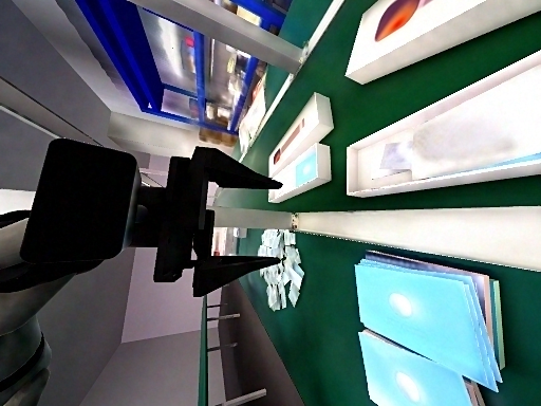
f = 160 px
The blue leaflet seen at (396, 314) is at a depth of 14.2 cm.
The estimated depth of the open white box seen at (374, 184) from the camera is 20.3 cm.
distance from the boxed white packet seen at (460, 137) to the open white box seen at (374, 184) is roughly 8.4 cm
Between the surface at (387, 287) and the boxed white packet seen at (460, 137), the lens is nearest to the boxed white packet seen at (460, 137).
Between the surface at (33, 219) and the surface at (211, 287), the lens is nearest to the surface at (33, 219).
